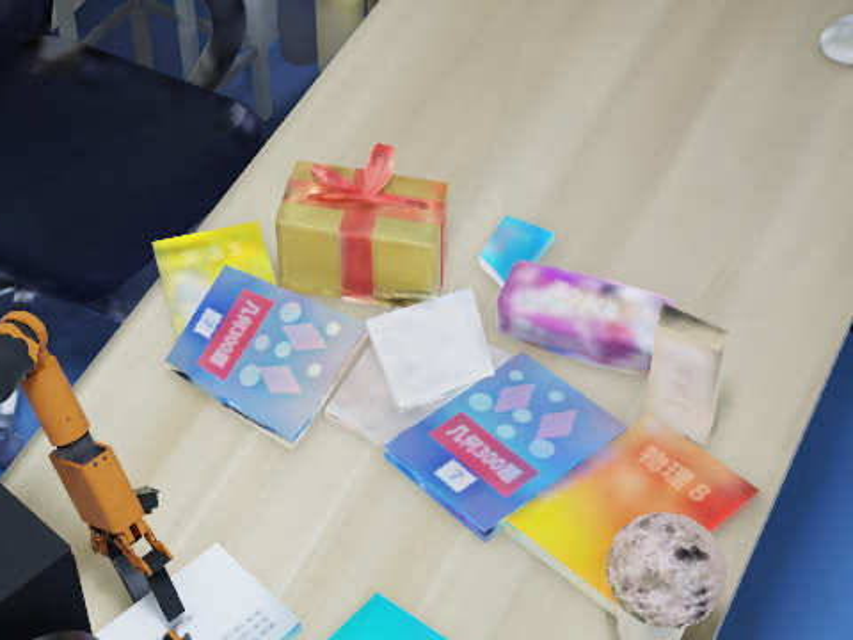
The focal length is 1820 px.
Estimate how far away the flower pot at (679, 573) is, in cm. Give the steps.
Physical size ≈ 11.8 cm
Edge pixels: (606, 576), (726, 576)
Size in pixels = 726 − 606 = 120 px
Distance from the camera = focal length × physical size ÷ size in pixels = 1820 × 11.8 ÷ 120 = 179.0 cm
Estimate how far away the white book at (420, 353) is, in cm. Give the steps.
Physical size ≈ 13.3 cm
Edge pixels: (382, 367), (483, 333)
Size in pixels = √((483 − 382)² + (367 − 333)²) = 107 px
Distance from the camera = focal length × physical size ÷ size in pixels = 1820 × 13.3 ÷ 107 = 226.2 cm
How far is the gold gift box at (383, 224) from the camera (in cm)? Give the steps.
Physical size ≈ 21.0 cm
Edge pixels: (279, 210), (447, 233)
Size in pixels = √((447 − 279)² + (233 − 210)²) = 170 px
Distance from the camera = focal length × physical size ÷ size in pixels = 1820 × 21.0 ÷ 170 = 224.8 cm
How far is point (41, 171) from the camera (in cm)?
288.8
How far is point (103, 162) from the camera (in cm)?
288.5
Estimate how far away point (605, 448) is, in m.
2.083
